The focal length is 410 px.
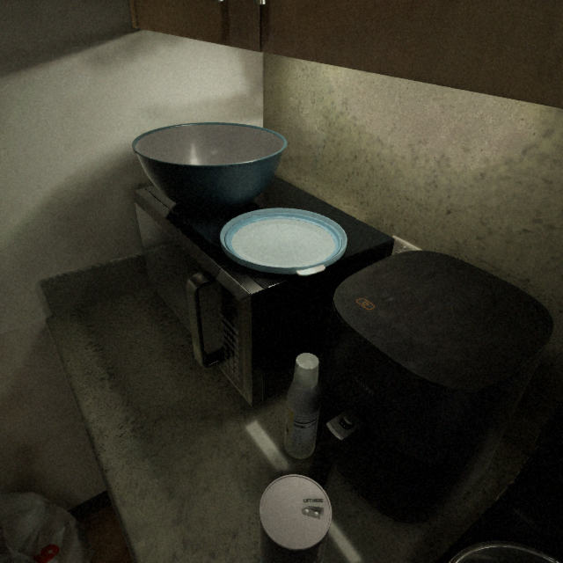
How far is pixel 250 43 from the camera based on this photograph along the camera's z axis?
501mm

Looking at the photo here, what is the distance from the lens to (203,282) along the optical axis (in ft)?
2.19

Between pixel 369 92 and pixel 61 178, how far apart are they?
63.7 centimetres

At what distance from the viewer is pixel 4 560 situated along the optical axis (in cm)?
104.3

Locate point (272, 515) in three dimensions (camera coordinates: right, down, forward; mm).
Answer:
(-11, 276, 481)

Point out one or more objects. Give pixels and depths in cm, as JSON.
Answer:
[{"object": "light blue lid", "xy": [275, 252], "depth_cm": 69.8}, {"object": "slender capped container", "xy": [300, 406], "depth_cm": 61.2}, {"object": "blue bowl", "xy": [220, 170], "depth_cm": 69.4}, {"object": "salt canister", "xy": [284, 539], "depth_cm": 46.0}, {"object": "black air fryer", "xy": [456, 383], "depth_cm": 45.4}, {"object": "black kitchen appliance", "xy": [361, 456], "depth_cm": 59.5}]

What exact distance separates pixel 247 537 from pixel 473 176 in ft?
2.08

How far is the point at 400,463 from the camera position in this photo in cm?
54.0

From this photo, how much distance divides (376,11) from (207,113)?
683 mm

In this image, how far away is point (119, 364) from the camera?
0.85m

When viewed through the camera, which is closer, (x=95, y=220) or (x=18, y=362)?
(x=95, y=220)

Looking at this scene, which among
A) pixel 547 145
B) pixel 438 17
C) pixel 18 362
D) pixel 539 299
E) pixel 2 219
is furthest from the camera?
pixel 18 362

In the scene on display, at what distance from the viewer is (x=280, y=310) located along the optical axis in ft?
2.17

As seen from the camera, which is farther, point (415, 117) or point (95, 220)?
point (95, 220)

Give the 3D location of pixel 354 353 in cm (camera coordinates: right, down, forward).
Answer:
(9.7, 9.4, 53.9)

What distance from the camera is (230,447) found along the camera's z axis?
27.69 inches

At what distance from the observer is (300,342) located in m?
0.74

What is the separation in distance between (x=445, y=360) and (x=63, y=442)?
3.780 ft
